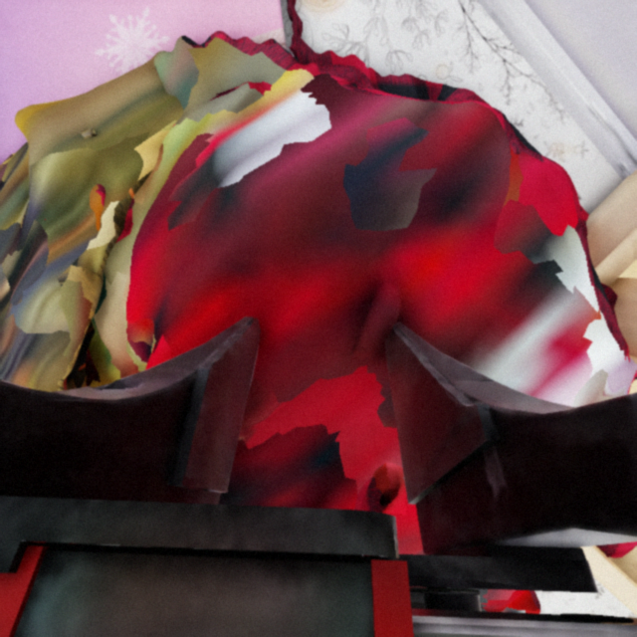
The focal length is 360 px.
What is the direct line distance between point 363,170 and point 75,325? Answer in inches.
5.9 inches
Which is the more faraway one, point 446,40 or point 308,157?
Point 446,40
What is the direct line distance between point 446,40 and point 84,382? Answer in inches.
12.2 inches
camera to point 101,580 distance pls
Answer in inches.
1.1 inches
